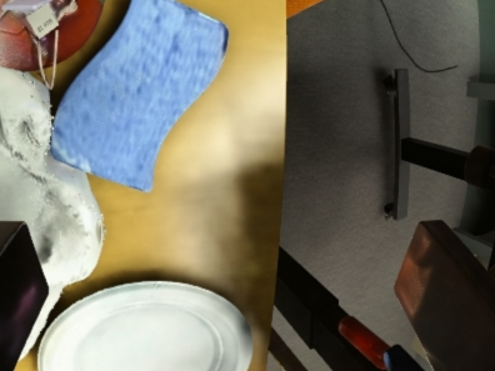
### Measure the sideways offset of the spot at pixel [51, 334] from the jaws. A rough figure will do.
Left 0.11m

### Measure the sideways offset of the spot at pixel [184, 0] from the jaws. A rough figure will do.
Left 0.02m

### how far is the spot at pixel [184, 0] in front of gripper along the direction its pointing
A rough figure will do.
Roughly 0.15m

### Distance from the jaw tips to the spot at pixel [51, 334] along the approach axis? A rough figure will do.
Roughly 0.06m

